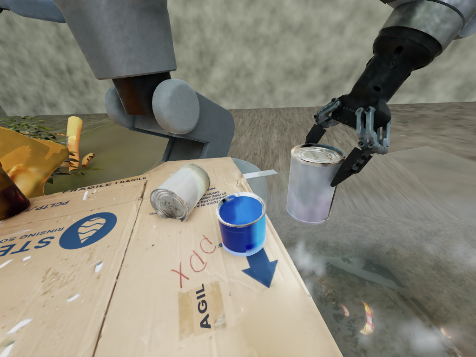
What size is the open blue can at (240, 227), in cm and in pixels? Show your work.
Real size: about 9.0 cm
Edges: (240, 192), (240, 256)
Size in the image = 256 - 192 = 64 px
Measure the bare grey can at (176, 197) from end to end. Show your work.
Real size: about 11.8 cm
Edges: (159, 215), (204, 170)
Size in the image = sqrt((204 - 159)^2 + (215 - 170)^2) = 64 px
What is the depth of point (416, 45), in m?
0.209
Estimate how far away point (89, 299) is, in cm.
23.5
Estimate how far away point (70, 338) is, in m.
0.200
